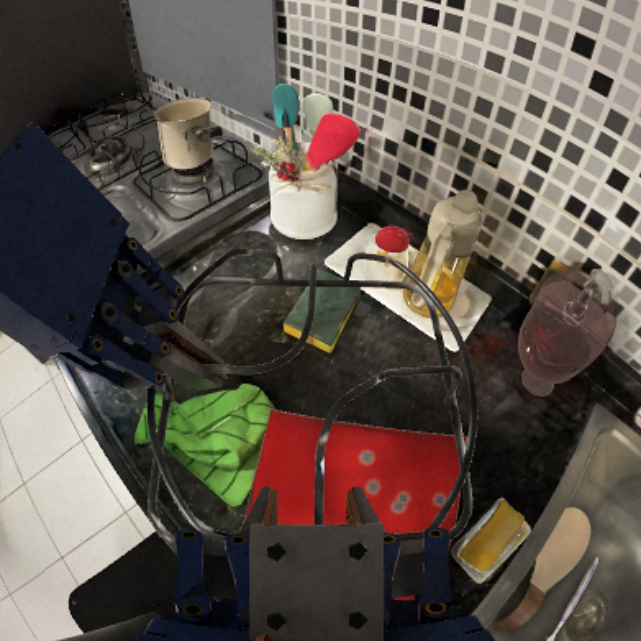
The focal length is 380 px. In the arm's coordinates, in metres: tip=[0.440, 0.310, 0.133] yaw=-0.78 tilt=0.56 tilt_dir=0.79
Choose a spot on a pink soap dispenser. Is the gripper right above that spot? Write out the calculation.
Pink soap dispenser: pixel (574, 346)
Where the gripper would land: (310, 520)
Gap right in the picture ≈ 0.325 m
Gap up in the picture ≈ 0.157 m
Picture right, in the arm's axes = (cos(yaw), sin(yaw)) = (cos(-0.78), sin(-0.78)) = (0.711, -0.703)
Picture up, in the arm's axes = (-sin(yaw), cos(yaw)) = (0.703, 0.711)
Move = gap right · picture right + gap up · picture up = 0.325 · (0.711, -0.703) + 0.157 · (0.703, 0.711) = (0.341, -0.117) m
Goal = tip + move = (0.440, 0.310) + (0.341, -0.117) = (0.781, 0.193) m
Length of the move = √(0.341² + (-0.117)²) = 0.361 m
Lined up (within 0.02 m)? 0.361 ≥ 0.02, so no
